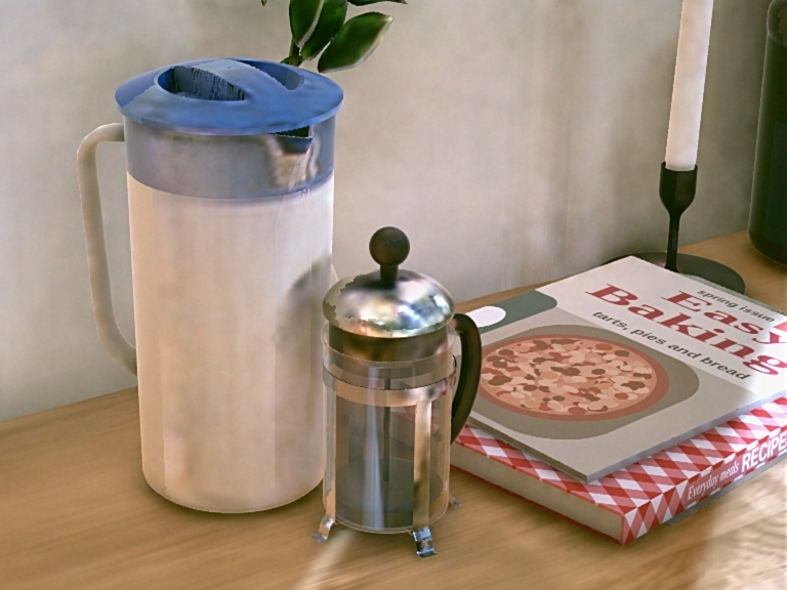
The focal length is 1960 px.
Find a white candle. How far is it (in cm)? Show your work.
Pixel: (678, 155)
Edge pixels: (674, 83), (703, 86)
Size in pixels = sqrt((703 - 674)^2 + (86 - 83)^2) = 29 px
Real size: about 2.1 cm
Depth = focal length * real size / size in pixels = 1960 * 2.1 / 29 = 141.9 cm
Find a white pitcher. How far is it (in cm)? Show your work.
Pixel: (203, 403)
Edge pixels: (189, 507), (213, 58)
Size in pixels = sqrt((213 - 189)^2 + (507 - 58)^2) = 450 px
Real size: about 26.1 cm
Depth = focal length * real size / size in pixels = 1960 * 26.1 / 450 = 113.7 cm
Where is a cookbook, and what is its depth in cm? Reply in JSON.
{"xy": [598, 412], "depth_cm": 121.4}
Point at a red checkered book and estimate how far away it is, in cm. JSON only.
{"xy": [659, 497], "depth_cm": 113.0}
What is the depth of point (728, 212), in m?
1.571
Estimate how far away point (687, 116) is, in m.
1.412
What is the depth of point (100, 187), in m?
1.233
